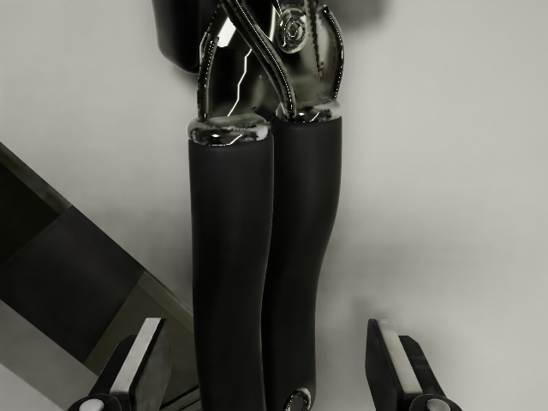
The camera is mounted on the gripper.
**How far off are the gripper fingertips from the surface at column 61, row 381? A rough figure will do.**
11 centimetres

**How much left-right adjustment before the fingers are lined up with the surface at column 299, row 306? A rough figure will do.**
right by 1 centimetre

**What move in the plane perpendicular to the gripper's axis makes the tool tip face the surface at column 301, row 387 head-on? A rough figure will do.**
right by 1 centimetre / down by 3 centimetres

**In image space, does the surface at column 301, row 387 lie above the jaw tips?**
no

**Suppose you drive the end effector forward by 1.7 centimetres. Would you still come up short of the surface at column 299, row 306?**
no

